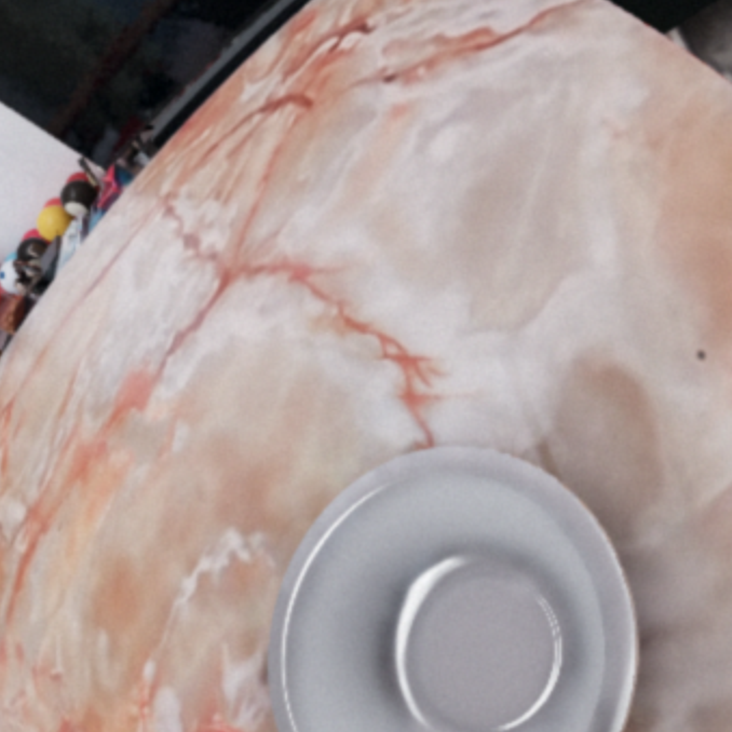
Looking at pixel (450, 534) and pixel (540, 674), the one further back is pixel (450, 534).
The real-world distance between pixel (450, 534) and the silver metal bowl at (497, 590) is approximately 0.026 m.
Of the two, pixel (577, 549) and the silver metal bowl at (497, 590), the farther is the silver metal bowl at (497, 590).
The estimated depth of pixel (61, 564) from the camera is 0.408 m.
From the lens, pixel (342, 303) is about 0.306 m away.
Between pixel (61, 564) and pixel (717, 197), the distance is 0.487 m.
